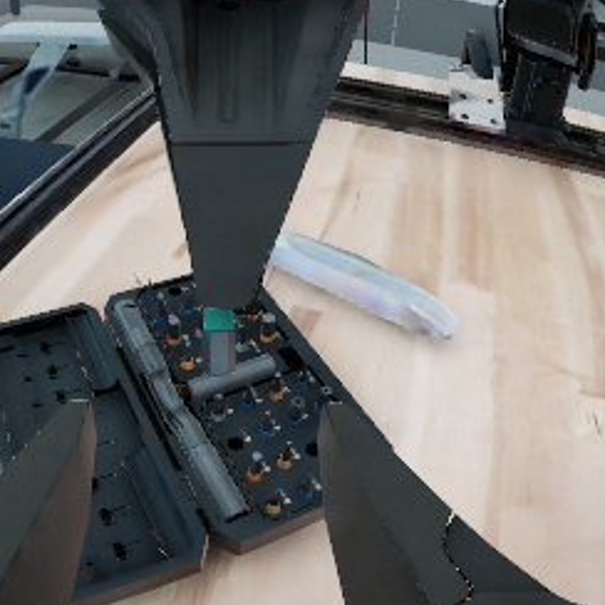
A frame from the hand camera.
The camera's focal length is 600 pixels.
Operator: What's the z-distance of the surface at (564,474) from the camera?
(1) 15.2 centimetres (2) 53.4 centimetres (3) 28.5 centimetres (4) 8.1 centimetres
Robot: 3
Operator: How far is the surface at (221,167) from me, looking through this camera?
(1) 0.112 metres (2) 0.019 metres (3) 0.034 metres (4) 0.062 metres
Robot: 1
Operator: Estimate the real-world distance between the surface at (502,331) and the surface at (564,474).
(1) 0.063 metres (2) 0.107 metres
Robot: 2
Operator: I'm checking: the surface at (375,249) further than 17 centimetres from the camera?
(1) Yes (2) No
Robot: 1
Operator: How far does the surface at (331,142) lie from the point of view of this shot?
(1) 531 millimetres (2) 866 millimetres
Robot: 1
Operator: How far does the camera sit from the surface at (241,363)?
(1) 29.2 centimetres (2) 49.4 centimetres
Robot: 1
